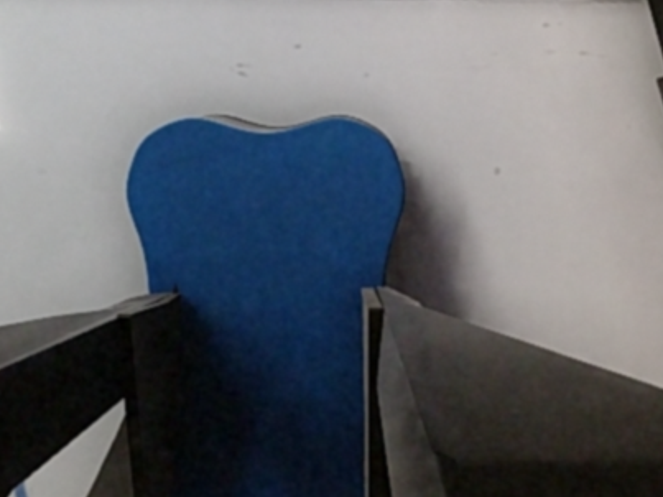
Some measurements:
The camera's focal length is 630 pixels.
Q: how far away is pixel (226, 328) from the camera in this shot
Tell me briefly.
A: Estimated at 0.09 meters.
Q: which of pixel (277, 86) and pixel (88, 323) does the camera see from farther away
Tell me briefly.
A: Pixel (277, 86) is deeper.
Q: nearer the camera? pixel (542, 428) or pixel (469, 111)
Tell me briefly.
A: That's pixel (542, 428).
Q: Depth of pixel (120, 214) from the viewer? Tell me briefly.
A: Approximately 0.11 meters.
